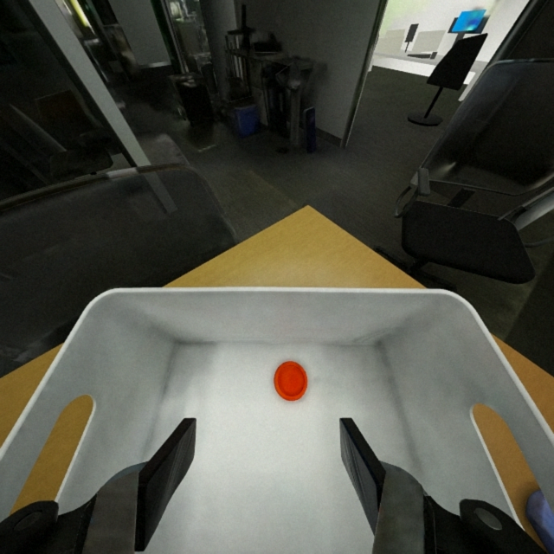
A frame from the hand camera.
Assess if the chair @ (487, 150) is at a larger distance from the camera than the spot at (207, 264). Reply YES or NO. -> YES.
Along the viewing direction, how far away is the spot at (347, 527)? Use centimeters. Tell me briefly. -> Estimated at 19.7 cm.
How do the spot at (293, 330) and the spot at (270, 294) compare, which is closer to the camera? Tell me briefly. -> Going with the spot at (270, 294).
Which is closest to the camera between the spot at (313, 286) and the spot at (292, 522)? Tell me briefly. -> The spot at (292, 522) is closest.
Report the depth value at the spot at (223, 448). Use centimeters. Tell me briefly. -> Estimated at 23.2 cm.
